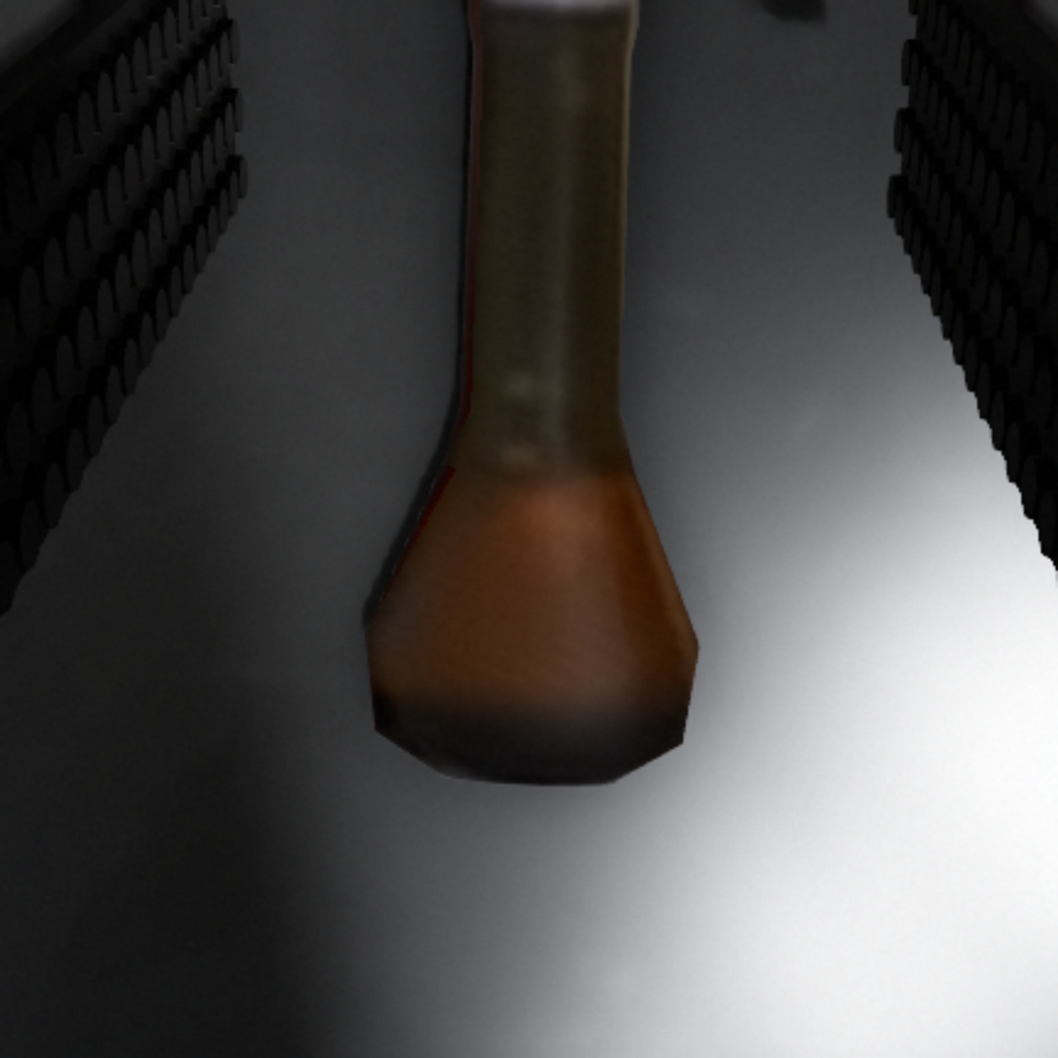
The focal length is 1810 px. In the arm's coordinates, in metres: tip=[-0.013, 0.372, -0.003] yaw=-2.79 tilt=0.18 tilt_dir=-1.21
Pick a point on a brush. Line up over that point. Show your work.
Brush: pixel (581, 650)
Where the gripper would land: (574, 58)
Error right in the image ≈ 0.002 m
Error up in the image ≈ -0.054 m
Image right, in the arm's axes = (cos(yaw), sin(yaw)) = (cos(-2.79), sin(-2.79)) = (-0.939, -0.344)
Image up, in the arm's axes = (-sin(yaw), cos(yaw)) = (0.344, -0.939)
Move = error right × image right + error up × image up = 0.002 × (-0.939, -0.344) + (-0.054) × (0.344, -0.939) = (-0.020, 0.050) m
Goal = tip + move = (-0.013, 0.372) + (-0.020, 0.050) = (-0.033, 0.422) m
Length of the move = √((-0.020)² + 0.050²) = 0.054 m
Lined up already (within 0.02 m)? 0.054 ≥ 0.02, so no
